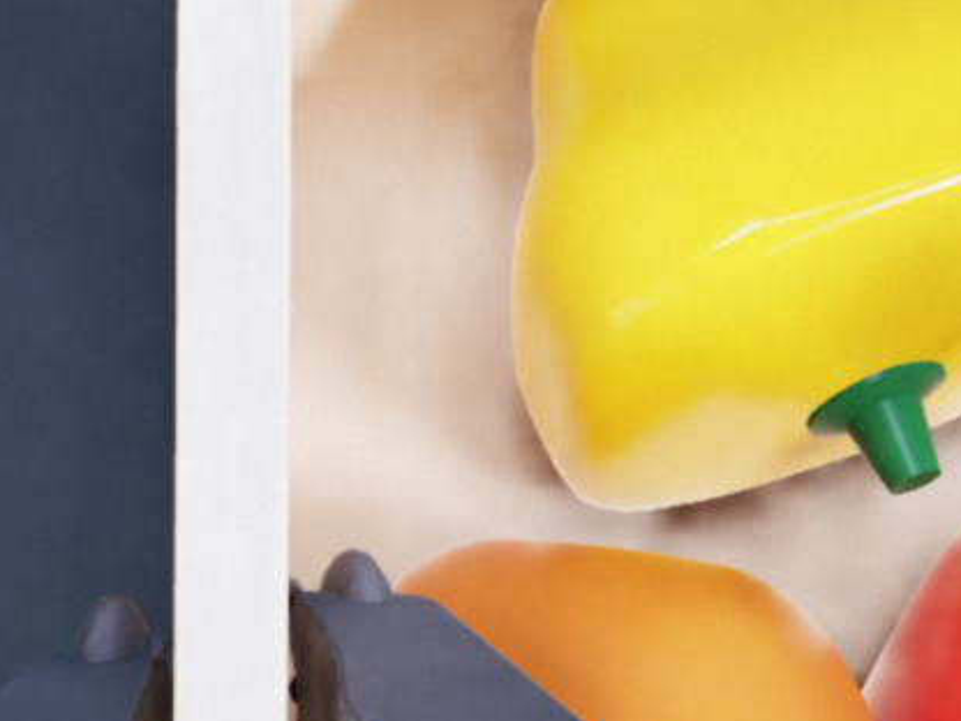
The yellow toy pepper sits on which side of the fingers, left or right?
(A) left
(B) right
B
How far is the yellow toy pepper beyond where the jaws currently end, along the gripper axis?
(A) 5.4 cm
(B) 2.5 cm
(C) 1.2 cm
B
